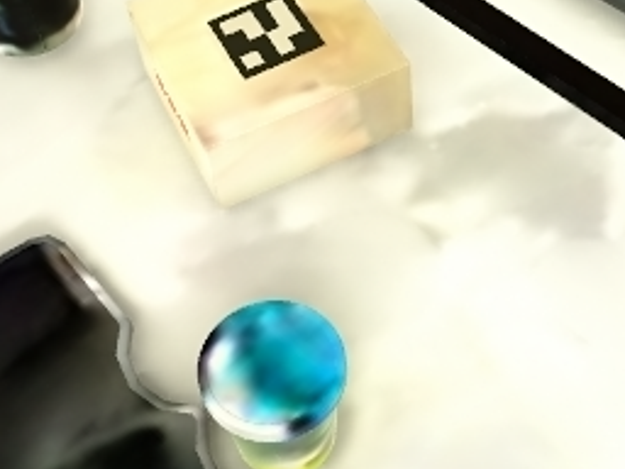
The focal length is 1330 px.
Let me know the depth of the beige box @ [279, 106]. No need to be exact.
roughly 0.76 metres
If you measured straight from the spot at pixel [281, 467] to the beige box @ [279, 106] with a ruler, what would you get? No need to be exact.
roughly 0.21 metres
How much further from the lens than the spot at pixel [281, 467] is the spot at pixel [25, 118]? No need to be exact.
roughly 0.17 metres
Camera-to-spot at pixel [435, 394] range? No need to be exact.
roughly 0.71 metres
What is the depth value of the spot at pixel [145, 28]? No need to be exact.
roughly 0.80 metres
